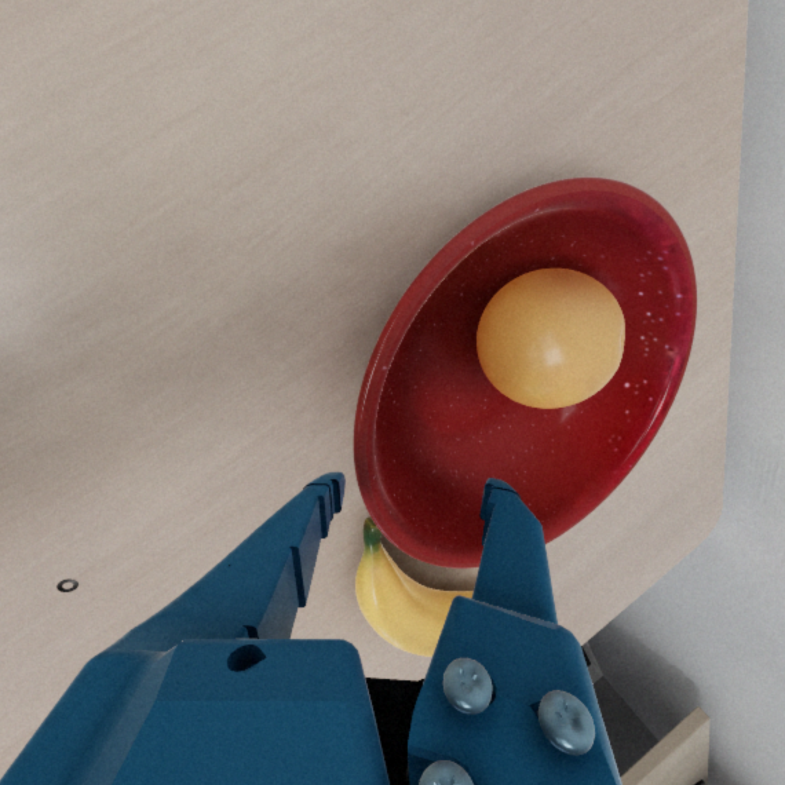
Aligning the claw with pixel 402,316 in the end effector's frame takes zero inches to the right and two inches up.
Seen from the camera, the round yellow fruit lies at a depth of six inches.
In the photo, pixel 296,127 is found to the left of the gripper.
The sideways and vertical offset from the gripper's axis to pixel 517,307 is two inches to the right and two inches up.
